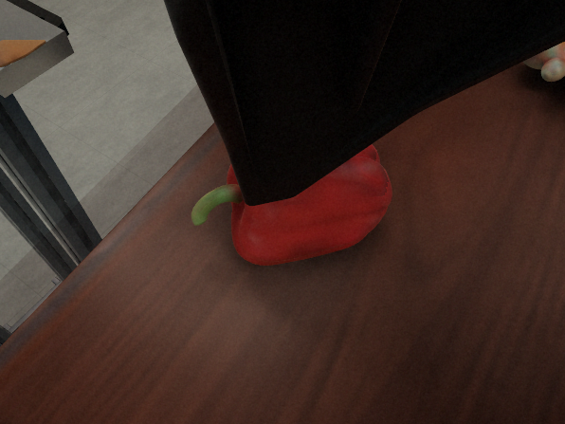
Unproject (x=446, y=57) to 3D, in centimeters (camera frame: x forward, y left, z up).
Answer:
(7.4, -2.7, 2.6)

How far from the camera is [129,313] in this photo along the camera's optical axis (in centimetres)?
17.4

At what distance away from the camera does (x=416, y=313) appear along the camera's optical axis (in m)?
0.176

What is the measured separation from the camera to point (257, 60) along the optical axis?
0.220 ft

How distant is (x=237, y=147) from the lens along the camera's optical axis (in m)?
0.081

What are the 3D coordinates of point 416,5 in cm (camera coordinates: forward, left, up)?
(6.4, -1.9, 3.0)

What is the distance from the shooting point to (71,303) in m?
0.176

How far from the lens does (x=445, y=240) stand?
194mm

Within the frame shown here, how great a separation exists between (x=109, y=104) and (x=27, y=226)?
2.409ft

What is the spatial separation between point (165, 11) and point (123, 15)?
141mm

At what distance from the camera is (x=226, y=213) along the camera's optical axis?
0.656 ft

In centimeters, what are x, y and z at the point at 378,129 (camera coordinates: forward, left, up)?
(8.6, -1.8, 1.6)

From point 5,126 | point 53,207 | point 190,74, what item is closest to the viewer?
point 5,126

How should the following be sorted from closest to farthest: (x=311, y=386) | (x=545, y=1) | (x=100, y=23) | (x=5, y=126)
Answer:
1. (x=545, y=1)
2. (x=311, y=386)
3. (x=5, y=126)
4. (x=100, y=23)

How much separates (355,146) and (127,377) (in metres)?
0.122

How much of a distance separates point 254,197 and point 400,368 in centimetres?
9.9

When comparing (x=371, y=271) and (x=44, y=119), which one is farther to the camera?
(x=44, y=119)

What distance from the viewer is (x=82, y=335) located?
0.169 metres

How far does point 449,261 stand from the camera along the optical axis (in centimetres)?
18.9

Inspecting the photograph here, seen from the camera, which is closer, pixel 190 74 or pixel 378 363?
pixel 378 363

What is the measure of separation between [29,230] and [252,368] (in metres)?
0.601

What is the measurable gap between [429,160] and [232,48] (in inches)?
6.83

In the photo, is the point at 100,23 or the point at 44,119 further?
the point at 100,23
